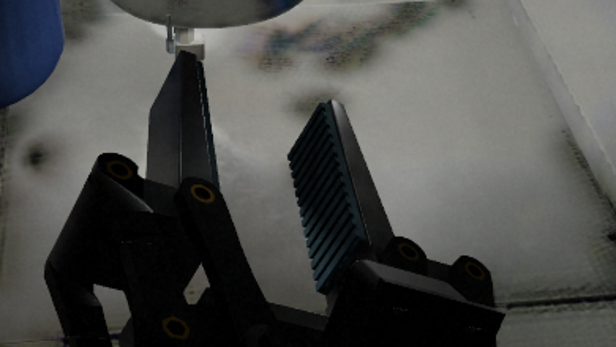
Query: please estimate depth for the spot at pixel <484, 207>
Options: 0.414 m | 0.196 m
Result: 0.414 m
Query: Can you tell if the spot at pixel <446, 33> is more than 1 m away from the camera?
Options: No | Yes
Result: No
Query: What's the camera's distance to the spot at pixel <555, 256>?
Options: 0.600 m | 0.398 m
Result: 0.398 m
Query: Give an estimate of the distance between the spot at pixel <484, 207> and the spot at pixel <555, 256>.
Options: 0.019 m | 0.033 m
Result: 0.033 m
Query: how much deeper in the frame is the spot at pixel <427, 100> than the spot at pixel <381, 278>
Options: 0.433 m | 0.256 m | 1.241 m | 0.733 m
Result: 0.256 m
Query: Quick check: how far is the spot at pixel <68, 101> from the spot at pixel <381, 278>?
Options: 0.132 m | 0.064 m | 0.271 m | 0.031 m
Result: 0.271 m
